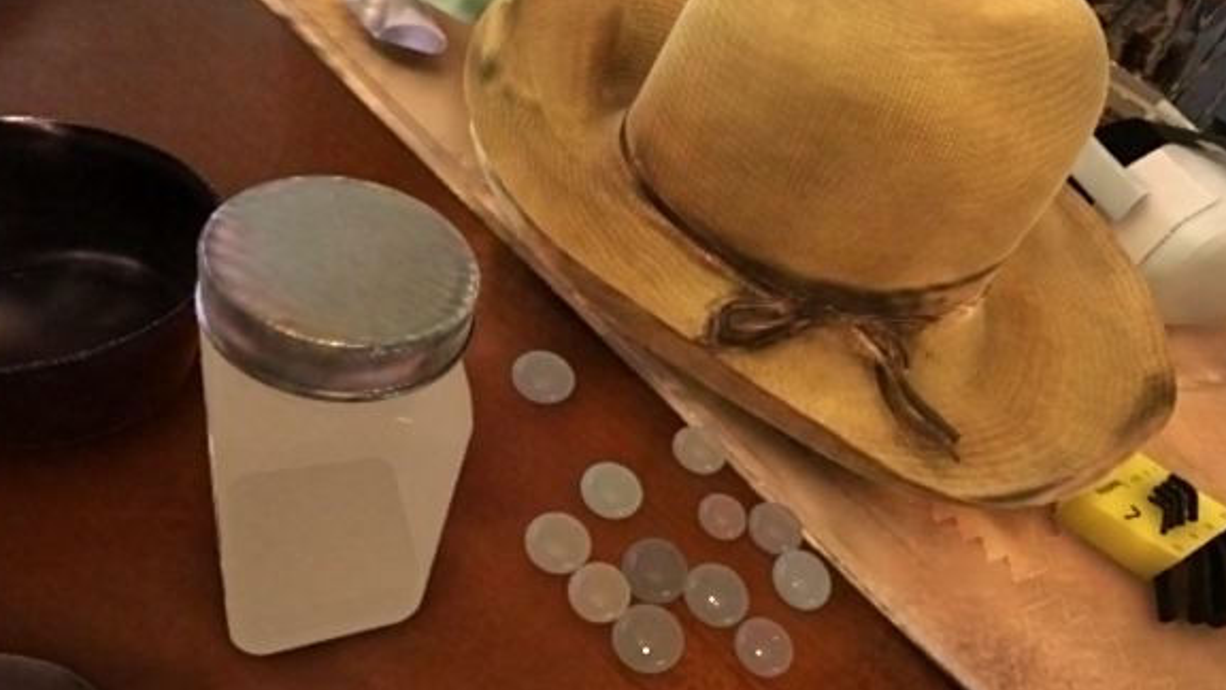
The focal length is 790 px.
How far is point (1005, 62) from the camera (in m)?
0.258
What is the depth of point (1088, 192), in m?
0.460
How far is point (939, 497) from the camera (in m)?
0.258
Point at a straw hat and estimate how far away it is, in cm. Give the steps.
Pixel: (801, 126)
Endpoints: (557, 276), (1074, 167)
Size in pixels = sqrt((1074 - 557)^2 + (276 - 167)^2) = 528 px
Actual size: about 19.5 cm
Distance from the camera = focal length * actual size / size in pixels = 790 * 19.5 / 528 = 29.2 cm
